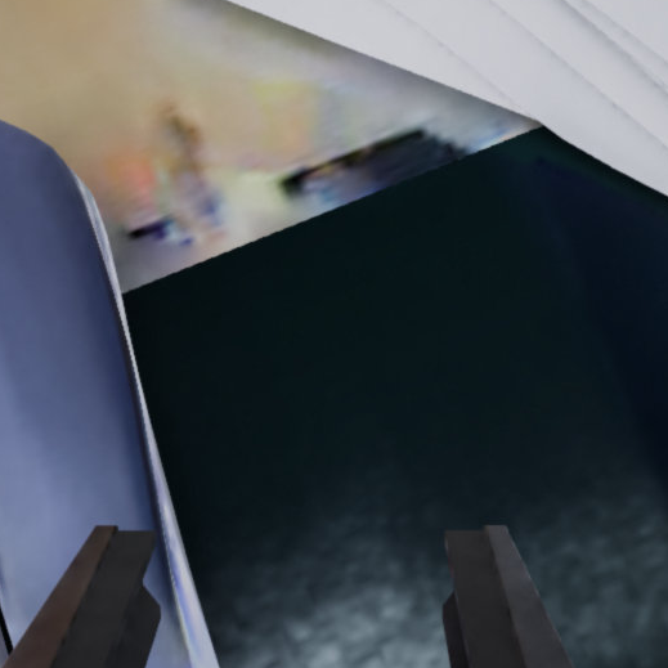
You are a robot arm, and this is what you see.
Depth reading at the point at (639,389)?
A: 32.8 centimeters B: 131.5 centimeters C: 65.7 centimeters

A

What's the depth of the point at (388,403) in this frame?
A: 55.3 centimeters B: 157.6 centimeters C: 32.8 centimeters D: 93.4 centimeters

C

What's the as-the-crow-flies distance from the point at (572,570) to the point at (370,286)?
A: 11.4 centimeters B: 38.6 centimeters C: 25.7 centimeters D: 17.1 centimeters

A

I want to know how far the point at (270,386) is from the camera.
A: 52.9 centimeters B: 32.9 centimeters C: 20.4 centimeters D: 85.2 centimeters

B

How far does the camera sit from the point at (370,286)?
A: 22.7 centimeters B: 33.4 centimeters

B

